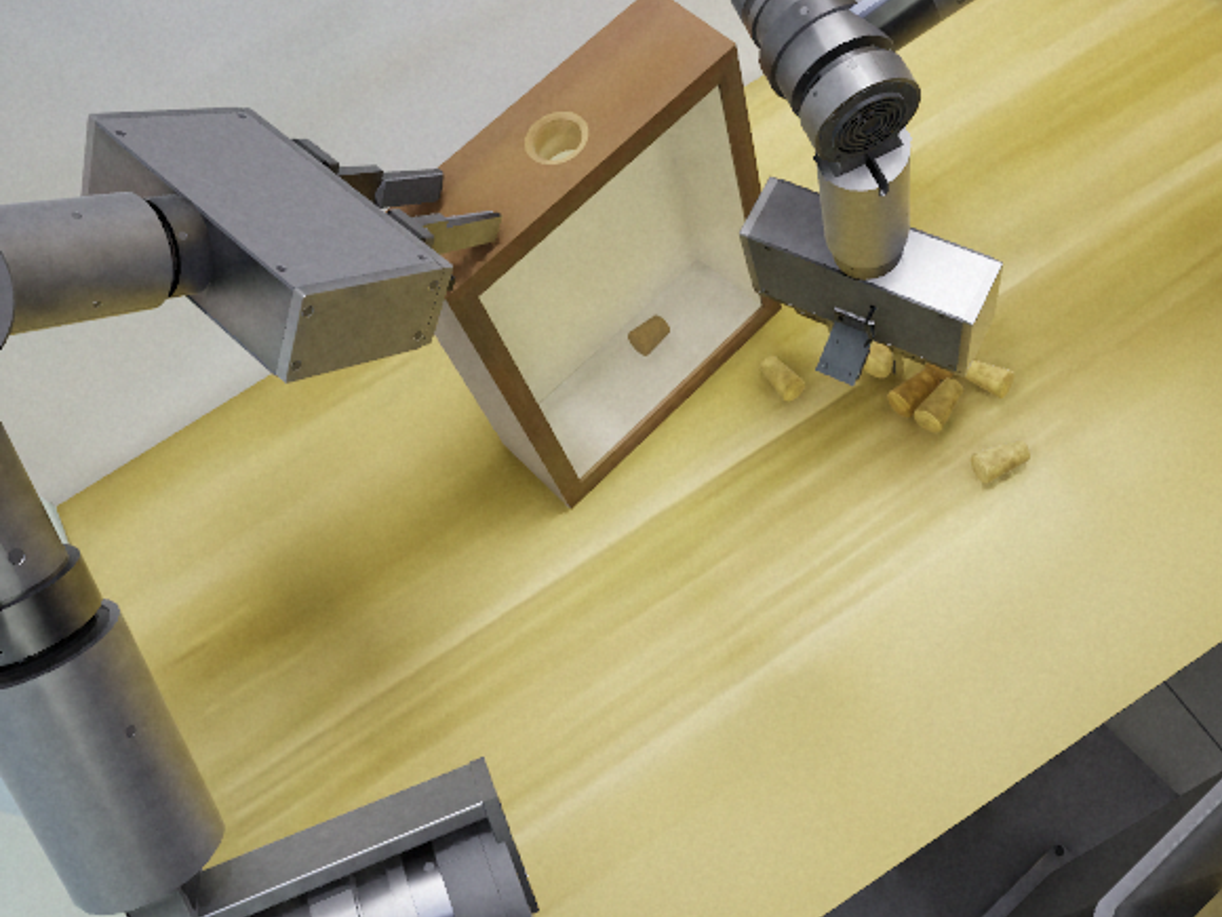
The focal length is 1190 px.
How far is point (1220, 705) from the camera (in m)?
1.468
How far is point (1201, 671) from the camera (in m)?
1.487
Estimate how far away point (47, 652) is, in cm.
41.3
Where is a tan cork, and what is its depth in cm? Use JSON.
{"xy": [995, 466], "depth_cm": 81.7}
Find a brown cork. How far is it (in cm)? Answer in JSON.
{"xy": [923, 382], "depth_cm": 85.0}
